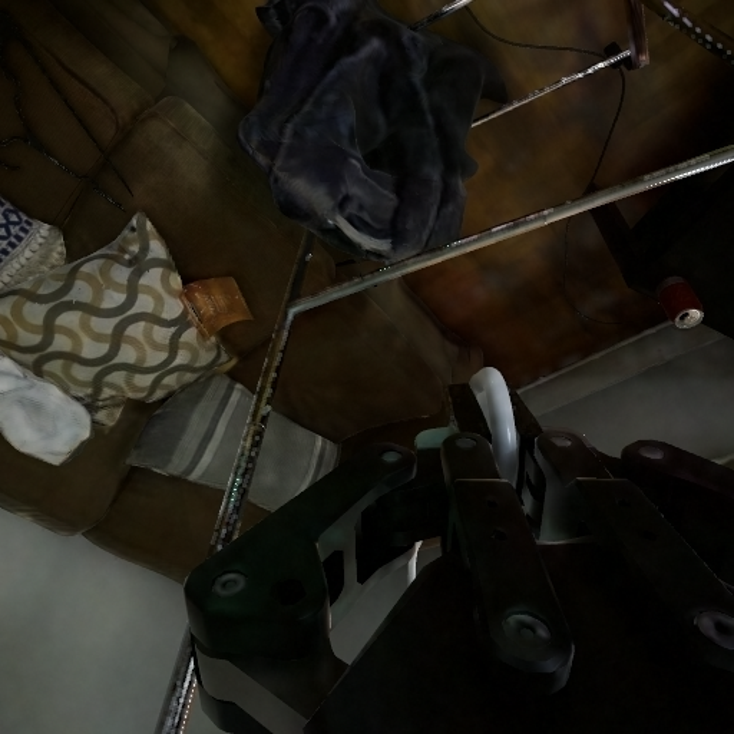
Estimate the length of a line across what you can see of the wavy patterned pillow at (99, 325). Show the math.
True size ≈ 35.9 cm
Endpoints: (64, 265), (143, 401)
Size in pixels = √((143 − 64)² + (401 − 265)²) = 157 px
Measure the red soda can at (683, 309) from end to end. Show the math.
True size ≈ 12.5 cm
Endpoints: (666, 278), (693, 326)
Size in pixels = √((693 − 666)² + (326 − 278)²) = 55 px
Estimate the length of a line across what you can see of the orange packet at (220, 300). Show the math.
True size ≈ 11.8 cm
Endpoints: (196, 313), (240, 291)
Size in pixels = √((240 − 196)² + (313 − 291)²) = 49 px
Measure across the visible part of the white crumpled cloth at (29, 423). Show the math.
True size ≈ 17.2 cm
Endpoints: (15, 448), (52, 385)
Size in pixels = √((52 − 15)² + (448 − 385)²) = 73 px
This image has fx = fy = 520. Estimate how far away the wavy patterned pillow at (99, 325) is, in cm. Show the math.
Depth = focal length × true size / size in pixels = 520 × 35.9 / 157 = 118.9 cm
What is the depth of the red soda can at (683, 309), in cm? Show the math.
Depth = focal length × true size / size in pixels = 520 × 12.5 / 55 = 118.2 cm
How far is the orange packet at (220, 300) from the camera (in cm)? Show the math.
Depth = focal length × true size / size in pixels = 520 × 11.8 / 49 = 125.2 cm
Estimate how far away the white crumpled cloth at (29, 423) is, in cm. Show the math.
Depth = focal length × true size / size in pixels = 520 × 17.2 / 73 = 122.5 cm
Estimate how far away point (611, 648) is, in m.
0.072
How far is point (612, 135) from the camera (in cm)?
141.1
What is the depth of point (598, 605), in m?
0.079
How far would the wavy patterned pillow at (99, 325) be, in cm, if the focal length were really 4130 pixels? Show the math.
Depth = focal length × true size / size in pixels = 4130 × 35.9 / 157 = 944.4 cm
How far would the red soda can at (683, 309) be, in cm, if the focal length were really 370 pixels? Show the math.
Depth = focal length × true size / size in pixels = 370 × 12.5 / 55 = 84.1 cm
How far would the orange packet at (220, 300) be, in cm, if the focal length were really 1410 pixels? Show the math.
Depth = focal length × true size / size in pixels = 1410 × 11.8 / 49 = 339.6 cm
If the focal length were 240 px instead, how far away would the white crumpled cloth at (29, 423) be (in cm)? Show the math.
Depth = focal length × true size / size in pixels = 240 × 17.2 / 73 = 56.5 cm
